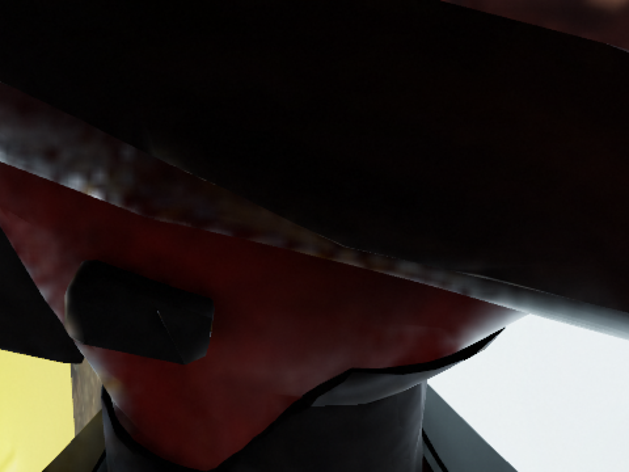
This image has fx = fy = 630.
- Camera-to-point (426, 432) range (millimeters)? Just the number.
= 81
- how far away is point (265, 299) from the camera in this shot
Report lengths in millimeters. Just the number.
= 43
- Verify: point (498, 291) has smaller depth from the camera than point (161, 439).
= Yes
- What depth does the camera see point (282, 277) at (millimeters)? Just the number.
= 41
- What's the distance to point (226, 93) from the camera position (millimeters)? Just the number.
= 25
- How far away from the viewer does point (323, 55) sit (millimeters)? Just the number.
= 24
